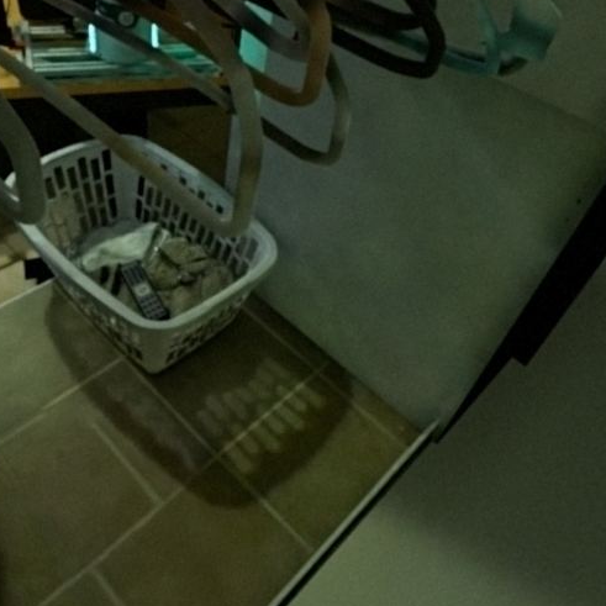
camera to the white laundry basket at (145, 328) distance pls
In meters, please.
1.1m

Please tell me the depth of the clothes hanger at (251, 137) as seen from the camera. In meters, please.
0.2m

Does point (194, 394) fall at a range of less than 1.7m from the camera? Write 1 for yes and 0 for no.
1

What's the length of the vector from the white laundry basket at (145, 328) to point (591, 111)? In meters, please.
0.8m

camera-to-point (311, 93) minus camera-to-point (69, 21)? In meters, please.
-1.2m

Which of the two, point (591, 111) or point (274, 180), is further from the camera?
point (274, 180)

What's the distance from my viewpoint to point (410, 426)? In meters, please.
1.4m

